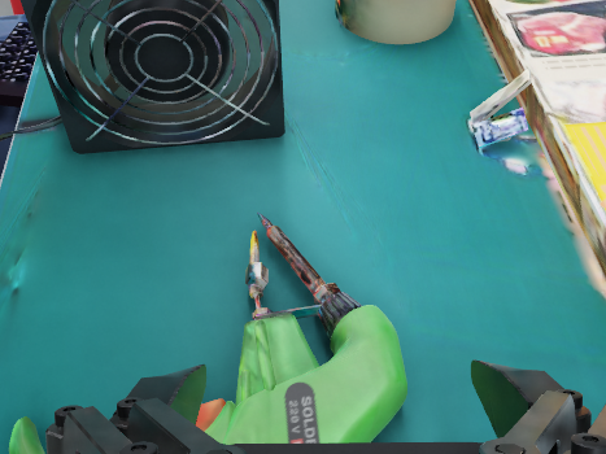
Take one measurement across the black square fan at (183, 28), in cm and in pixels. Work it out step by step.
Real size ≈ 12.1 cm
Edge pixels: (32, 35), (279, 24)
Apparent size = √((279 − 32)² + (35 − 24)²) = 247 px
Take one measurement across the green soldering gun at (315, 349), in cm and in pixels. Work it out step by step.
Real size ≈ 7.1 cm
Edge pixels: (244, 329), (405, 376)
Apparent size = √((405 − 244)² + (376 − 329)²) = 168 px
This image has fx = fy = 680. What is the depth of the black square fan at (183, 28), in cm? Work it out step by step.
Depth = focal length × real size ÷ apparent size = 680 × 12.1 ÷ 247 = 33.3 cm
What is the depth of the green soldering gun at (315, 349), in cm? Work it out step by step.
Depth = focal length × real size ÷ apparent size = 680 × 7.1 ÷ 168 = 28.7 cm
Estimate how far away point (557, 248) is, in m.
0.34
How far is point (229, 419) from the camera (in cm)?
25.6
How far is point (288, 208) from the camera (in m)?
0.36
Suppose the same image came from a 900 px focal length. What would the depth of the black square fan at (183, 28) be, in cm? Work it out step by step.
Depth = focal length × real size ÷ apparent size = 900 × 12.1 ÷ 247 = 44.1 cm
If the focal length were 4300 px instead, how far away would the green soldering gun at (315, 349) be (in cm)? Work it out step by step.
Depth = focal length × real size ÷ apparent size = 4300 × 7.1 ÷ 168 = 181.7 cm
